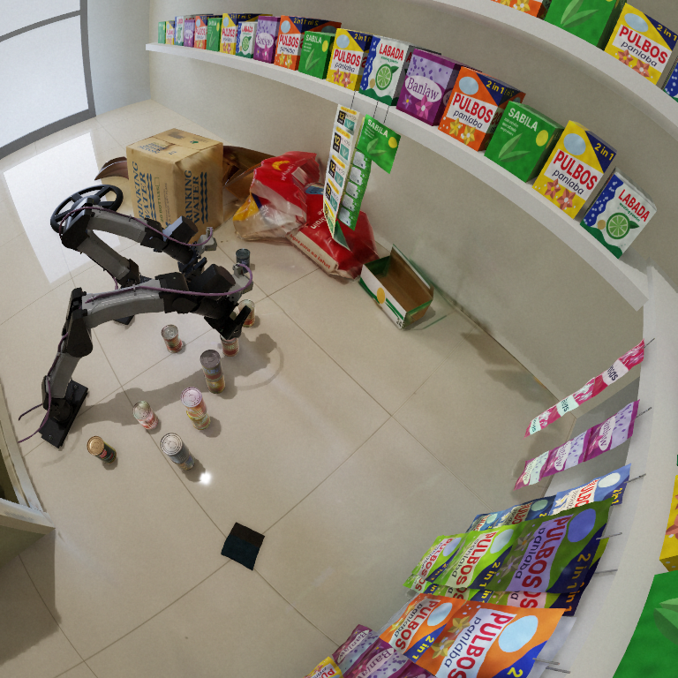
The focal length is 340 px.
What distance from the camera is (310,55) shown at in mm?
874

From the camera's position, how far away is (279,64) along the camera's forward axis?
979 millimetres

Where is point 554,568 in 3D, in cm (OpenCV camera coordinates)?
(23.3, 24.9, 25.3)

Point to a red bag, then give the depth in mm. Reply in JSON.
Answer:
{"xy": [274, 194], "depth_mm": 1171}

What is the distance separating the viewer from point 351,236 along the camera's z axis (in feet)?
4.201

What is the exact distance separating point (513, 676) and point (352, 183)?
116.9 cm

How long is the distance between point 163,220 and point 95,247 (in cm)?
39.5

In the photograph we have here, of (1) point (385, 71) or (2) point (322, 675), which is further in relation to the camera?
(1) point (385, 71)

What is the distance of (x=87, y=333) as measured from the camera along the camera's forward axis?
56.5cm

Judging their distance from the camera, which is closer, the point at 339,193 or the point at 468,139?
the point at 468,139

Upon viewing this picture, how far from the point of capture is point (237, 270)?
0.809 m

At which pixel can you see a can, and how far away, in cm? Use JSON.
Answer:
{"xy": [214, 368], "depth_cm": 81.2}

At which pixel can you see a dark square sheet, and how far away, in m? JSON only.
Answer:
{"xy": [244, 537], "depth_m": 0.714}

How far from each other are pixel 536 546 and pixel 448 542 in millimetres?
288

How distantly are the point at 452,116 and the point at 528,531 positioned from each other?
928 millimetres

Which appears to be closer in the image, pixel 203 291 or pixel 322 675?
pixel 322 675

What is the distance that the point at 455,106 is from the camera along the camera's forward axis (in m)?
0.699

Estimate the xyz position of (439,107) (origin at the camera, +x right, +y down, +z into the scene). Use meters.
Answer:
(0.269, -0.621, 0.732)

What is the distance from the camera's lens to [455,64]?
2.050 feet

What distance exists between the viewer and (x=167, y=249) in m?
0.914
